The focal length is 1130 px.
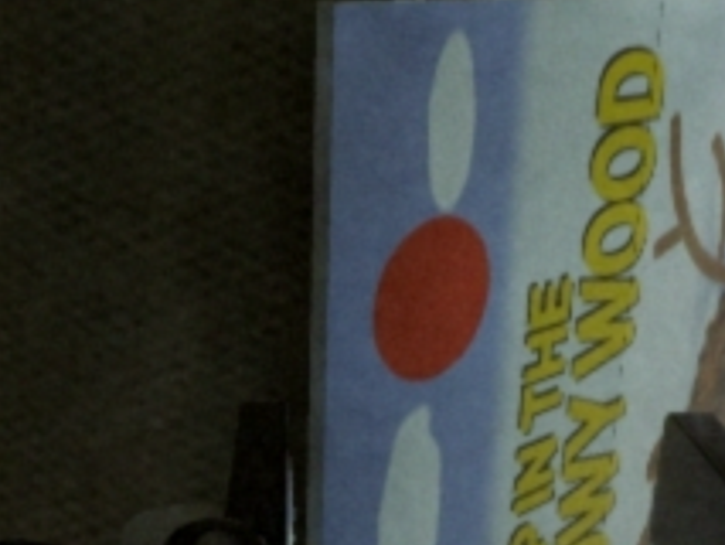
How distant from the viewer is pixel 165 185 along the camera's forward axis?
18.6 cm

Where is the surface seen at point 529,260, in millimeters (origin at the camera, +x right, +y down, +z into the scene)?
(27, -2, 190)

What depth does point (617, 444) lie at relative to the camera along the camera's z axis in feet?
0.74

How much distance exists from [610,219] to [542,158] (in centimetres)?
2.5

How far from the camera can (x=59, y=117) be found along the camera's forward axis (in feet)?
0.61

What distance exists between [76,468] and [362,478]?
57 millimetres

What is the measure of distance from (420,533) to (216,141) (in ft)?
0.24

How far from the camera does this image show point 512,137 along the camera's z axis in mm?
179

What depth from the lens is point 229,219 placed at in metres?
0.19

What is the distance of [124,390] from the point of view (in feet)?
0.64

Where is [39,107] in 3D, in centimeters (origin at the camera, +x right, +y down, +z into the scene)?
(-5.5, -2.8, 18.7)

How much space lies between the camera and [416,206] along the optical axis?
16.7 centimetres

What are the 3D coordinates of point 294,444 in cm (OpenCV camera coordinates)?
(-1.2, 3.0, 19.8)

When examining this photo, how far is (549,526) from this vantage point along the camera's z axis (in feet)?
0.70

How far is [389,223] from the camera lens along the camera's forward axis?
0.538 ft
